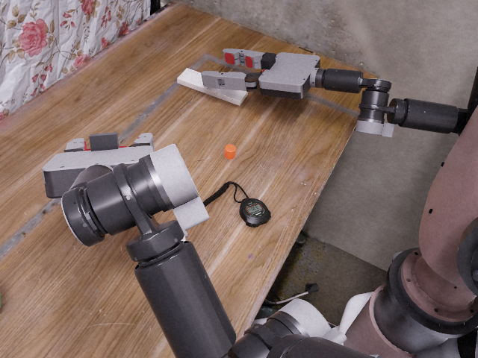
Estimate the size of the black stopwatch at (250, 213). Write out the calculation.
Physical span ≈ 6.0 cm
Edge pixels: (242, 219), (265, 204)
Apparent span = √((265 − 242)² + (219 − 204)²) = 27 px
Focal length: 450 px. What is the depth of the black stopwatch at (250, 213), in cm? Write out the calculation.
Depth = focal length × physical span / apparent span = 450 × 6.0 / 27 = 100.0 cm
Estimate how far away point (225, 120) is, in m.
1.149
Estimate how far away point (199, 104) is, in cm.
118.1
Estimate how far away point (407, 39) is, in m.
1.256
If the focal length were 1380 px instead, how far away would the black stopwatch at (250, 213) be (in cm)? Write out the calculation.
Depth = focal length × physical span / apparent span = 1380 × 6.0 / 27 = 306.7 cm
